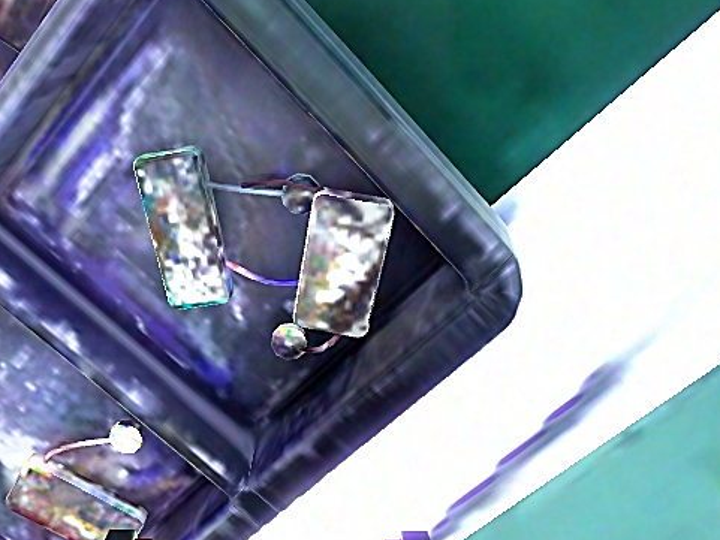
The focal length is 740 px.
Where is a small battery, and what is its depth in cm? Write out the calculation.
Position in the image: (340, 295)
Edge pixels: (315, 187), (343, 334)
Size in pixels = √((343 − 315)² + (334 − 187)²) = 150 px
Actual size ≈ 3.0 cm
Distance from the camera = focal length × actual size / size in pixels = 740 × 3.0 / 150 = 14.8 cm
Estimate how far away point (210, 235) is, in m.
0.143
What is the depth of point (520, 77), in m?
0.169
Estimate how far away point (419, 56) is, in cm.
17.3
